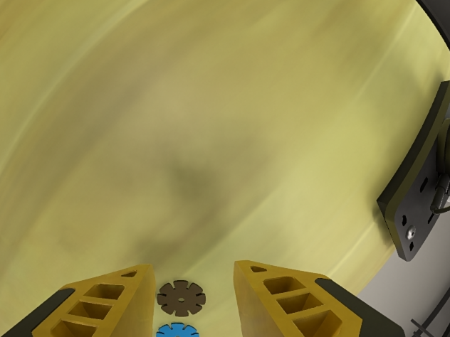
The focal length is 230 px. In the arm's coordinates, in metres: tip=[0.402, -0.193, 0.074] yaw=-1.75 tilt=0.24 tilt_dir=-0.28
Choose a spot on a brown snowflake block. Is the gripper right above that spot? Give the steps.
Brown snowflake block: pixel (172, 304)
Going straight down, the gripper lands at: (189, 233)
Gap right in the picture ≈ -0.015 m
Gap up in the picture ≈ -0.053 m
Picture right, in the arm's axes = (cos(yaw), sin(yaw)) = (cos(-1.75), sin(-1.75)) = (-0.178, -0.984)
Picture up, in the arm's axes = (-sin(yaw), cos(yaw)) = (0.984, -0.178)
Move = gap right × picture right + gap up × picture up = -0.015 × (-0.178, -0.984) + (-0.053) × (0.984, -0.178) = (-0.049, 0.024) m
Goal = tip + move = (0.402, -0.193) + (-0.049, 0.024) = (0.353, -0.169) m
Length of the move = √((-0.049)² + 0.024²) = 0.055 m
Lined up (within 0.02 m)? 0.055 ≥ 0.02, so no
